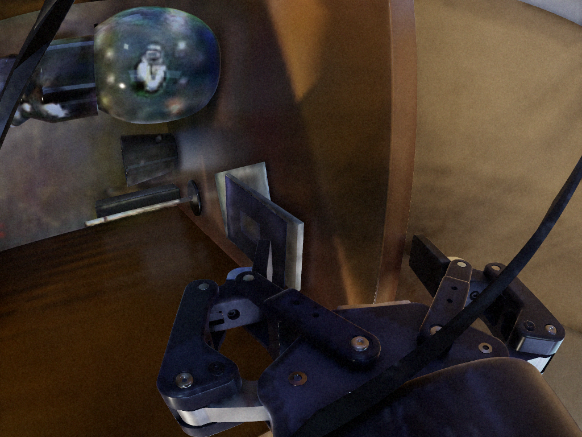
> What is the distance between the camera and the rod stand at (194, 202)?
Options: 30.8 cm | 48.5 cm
30.8 cm
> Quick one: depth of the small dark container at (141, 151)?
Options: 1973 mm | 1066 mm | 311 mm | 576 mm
311 mm
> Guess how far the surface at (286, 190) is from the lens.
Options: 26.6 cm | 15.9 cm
15.9 cm
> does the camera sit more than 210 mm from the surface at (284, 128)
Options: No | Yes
No
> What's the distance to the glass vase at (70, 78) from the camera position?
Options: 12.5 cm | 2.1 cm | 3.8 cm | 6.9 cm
12.5 cm
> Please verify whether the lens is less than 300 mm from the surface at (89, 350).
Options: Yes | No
Yes
